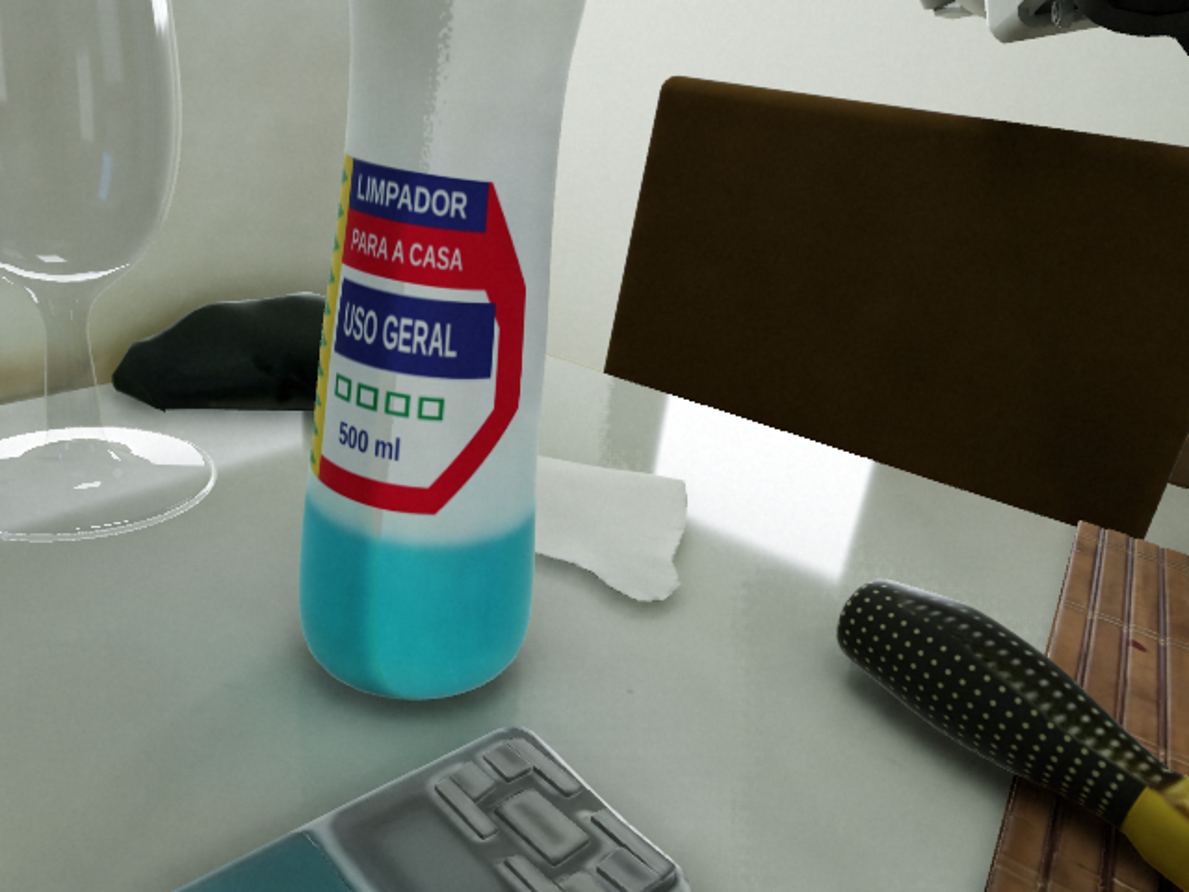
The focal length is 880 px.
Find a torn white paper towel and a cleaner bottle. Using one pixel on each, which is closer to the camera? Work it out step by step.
Torn white paper towel: at (640, 552), depth ≈ 33.0 cm
Cleaner bottle: at (411, 223), depth ≈ 19.5 cm
Comparison: 19.5 < 33.0
Answer: cleaner bottle
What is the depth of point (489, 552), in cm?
22.9
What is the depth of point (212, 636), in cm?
25.8
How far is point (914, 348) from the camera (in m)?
0.655
